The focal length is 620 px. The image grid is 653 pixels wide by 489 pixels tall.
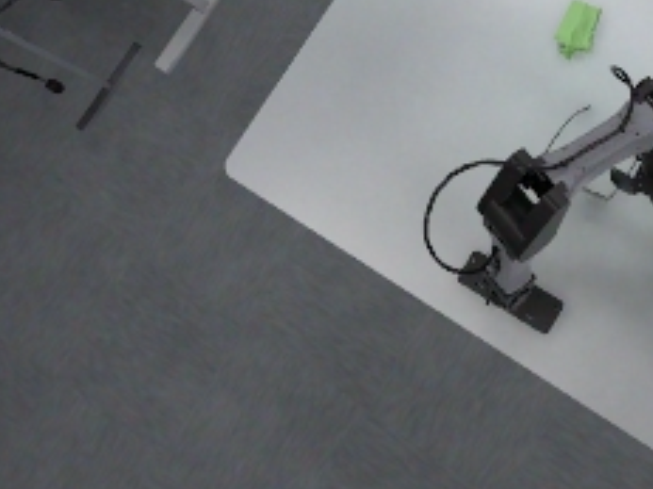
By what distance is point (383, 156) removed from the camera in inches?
50.04

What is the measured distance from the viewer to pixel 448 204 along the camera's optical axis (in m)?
1.19

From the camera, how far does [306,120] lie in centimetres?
136.1

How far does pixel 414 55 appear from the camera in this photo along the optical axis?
1279 mm

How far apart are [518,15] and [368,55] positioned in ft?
1.07

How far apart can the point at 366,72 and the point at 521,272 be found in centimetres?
61.2

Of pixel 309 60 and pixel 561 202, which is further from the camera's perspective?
pixel 309 60

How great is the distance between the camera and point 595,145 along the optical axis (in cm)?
68.8

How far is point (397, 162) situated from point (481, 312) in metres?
0.35

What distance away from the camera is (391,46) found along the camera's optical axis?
1305 millimetres

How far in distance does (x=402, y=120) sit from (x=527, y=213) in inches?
22.90

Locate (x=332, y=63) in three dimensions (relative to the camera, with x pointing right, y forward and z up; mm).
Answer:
(11, 1359, 385)

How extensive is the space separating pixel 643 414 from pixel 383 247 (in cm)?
57.5

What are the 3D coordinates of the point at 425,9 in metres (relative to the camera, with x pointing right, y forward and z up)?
(0.198, 1.285, 0.494)

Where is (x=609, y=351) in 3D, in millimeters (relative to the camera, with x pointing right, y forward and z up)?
(483, 1014, -194)

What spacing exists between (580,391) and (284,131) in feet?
2.63

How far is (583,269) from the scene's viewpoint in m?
1.06

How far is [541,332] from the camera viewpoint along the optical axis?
1.06 m

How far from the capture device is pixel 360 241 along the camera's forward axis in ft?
4.14
